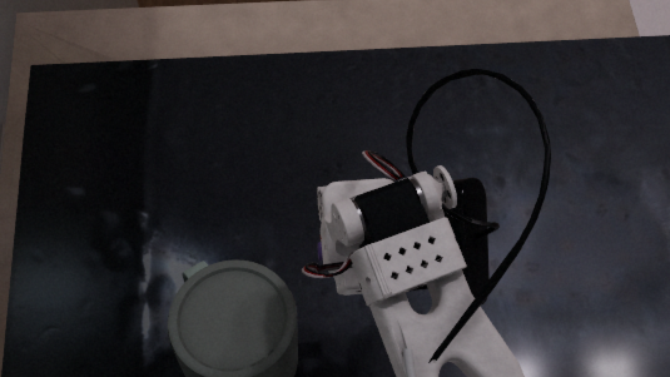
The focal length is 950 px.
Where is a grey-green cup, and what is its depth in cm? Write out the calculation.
Location: (247, 352)
Endpoints: (169, 338), (297, 338)
Size in the image = 297 - 169 = 128 px
Actual size ≈ 8.6 cm
Depth = focal length × actual size / size in the image = 950 × 8.6 / 128 = 63.8 cm
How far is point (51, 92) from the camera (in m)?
0.839
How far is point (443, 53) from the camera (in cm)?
89.2
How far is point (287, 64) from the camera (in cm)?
87.3
